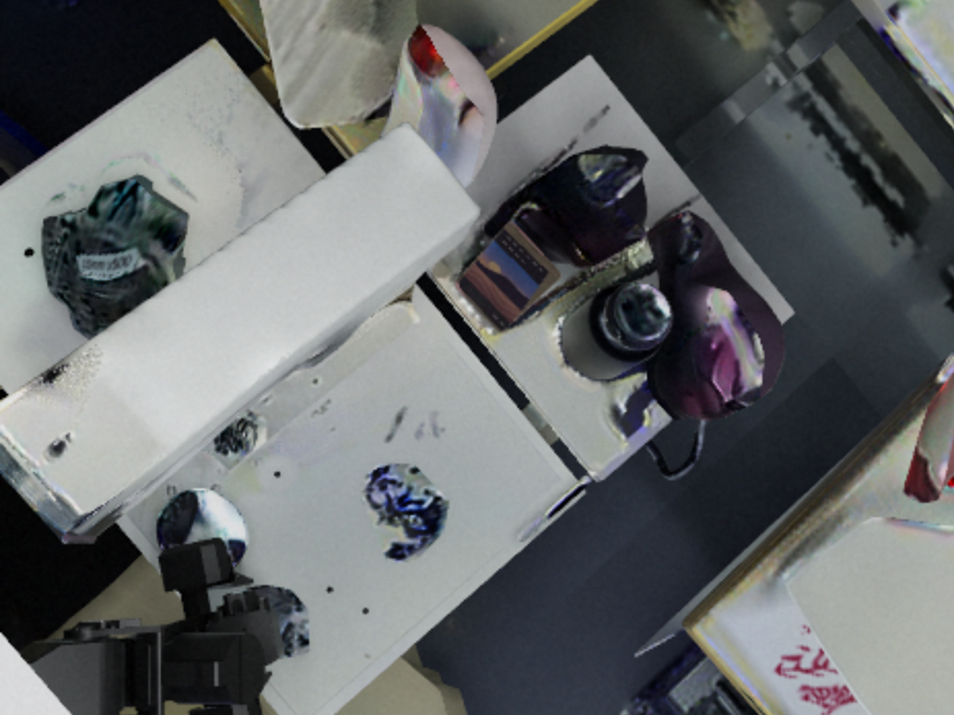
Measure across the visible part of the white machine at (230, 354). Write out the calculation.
Physical size ≈ 39.2 cm
Endpoints: (25, 498), (465, 191)
Apparent size = √((465 - 25)² + (498 - 191)²) = 537 px
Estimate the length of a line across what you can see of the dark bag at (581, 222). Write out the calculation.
Physical size ≈ 10.0 cm
Endpoints: (550, 169), (604, 259)
Apparent size = √((604 - 550)² + (259 - 169)²) = 105 px
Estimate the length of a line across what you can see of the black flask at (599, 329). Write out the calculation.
Physical size ≈ 7.9 cm
Endpoints: (581, 305), (628, 368)
Apparent size = √((628 - 581)² + (368 - 305)²) = 79 px
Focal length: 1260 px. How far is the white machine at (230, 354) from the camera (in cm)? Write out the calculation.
Depth = focal length · physical size / apparent size = 1260 · 39.2 / 537 = 92.0 cm
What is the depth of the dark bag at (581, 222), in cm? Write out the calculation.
Depth = focal length · physical size / apparent size = 1260 · 10.0 / 105 = 120.0 cm
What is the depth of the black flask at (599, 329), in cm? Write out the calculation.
Depth = focal length · physical size / apparent size = 1260 · 7.9 / 79 = 126.0 cm
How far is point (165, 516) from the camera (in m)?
1.25
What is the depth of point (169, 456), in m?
0.88
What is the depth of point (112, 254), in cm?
122.5
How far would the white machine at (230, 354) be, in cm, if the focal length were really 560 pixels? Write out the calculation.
Depth = focal length · physical size / apparent size = 560 · 39.2 / 537 = 40.9 cm
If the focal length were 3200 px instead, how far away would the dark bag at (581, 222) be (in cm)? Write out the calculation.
Depth = focal length · physical size / apparent size = 3200 · 10.0 / 105 = 304.8 cm
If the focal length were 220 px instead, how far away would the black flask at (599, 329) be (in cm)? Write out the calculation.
Depth = focal length · physical size / apparent size = 220 · 7.9 / 79 = 22.0 cm
